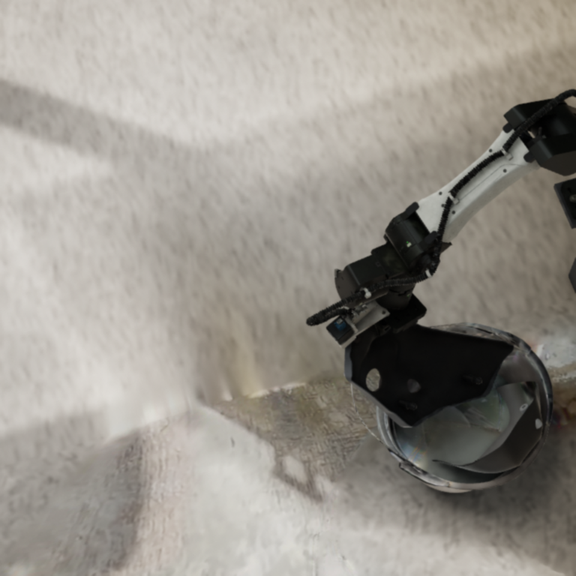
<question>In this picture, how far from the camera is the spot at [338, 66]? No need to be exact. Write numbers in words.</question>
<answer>two hundred seventy-four centimetres</answer>
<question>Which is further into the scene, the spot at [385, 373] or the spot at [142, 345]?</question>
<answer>the spot at [142, 345]</answer>
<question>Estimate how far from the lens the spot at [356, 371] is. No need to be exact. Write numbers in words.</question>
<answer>two hundred four centimetres</answer>
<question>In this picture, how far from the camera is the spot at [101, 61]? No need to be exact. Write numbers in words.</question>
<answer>two hundred seventy-six centimetres</answer>
